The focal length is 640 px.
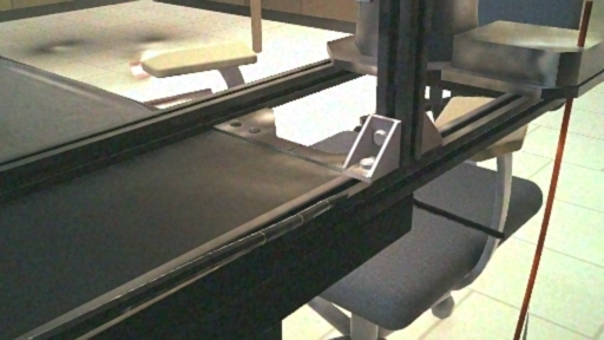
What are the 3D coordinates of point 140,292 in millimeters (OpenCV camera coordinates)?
(-43, 33, 172)

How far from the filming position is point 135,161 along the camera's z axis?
419 mm

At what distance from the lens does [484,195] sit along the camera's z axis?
1.085 meters

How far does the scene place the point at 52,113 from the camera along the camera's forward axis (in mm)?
504

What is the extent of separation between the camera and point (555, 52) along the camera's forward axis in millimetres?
457

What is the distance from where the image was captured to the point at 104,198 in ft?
1.211

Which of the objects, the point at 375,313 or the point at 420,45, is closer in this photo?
the point at 420,45

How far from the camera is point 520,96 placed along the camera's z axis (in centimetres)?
48.6

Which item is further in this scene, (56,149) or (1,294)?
(56,149)

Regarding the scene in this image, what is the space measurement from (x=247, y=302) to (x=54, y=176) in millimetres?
169

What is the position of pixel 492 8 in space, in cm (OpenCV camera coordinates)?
(34.1, -28.8, 115.4)

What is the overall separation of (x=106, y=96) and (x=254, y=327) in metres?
0.321

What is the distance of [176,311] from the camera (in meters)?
0.260

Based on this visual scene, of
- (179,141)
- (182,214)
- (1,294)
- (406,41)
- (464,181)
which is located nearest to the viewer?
(1,294)

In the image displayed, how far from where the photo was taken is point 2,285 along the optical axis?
29.0 centimetres

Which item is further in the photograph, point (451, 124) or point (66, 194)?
point (451, 124)

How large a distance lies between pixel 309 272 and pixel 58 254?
123 mm

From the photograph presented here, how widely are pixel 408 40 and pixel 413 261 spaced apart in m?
0.611

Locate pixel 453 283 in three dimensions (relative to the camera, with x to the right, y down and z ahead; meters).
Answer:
(0.217, 0.163, 0.923)

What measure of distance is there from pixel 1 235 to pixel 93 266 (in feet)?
0.209

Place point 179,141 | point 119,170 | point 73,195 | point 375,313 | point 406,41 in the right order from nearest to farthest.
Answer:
point 406,41
point 73,195
point 119,170
point 179,141
point 375,313

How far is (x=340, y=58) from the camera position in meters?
0.546

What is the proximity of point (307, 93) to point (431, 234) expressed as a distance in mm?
493
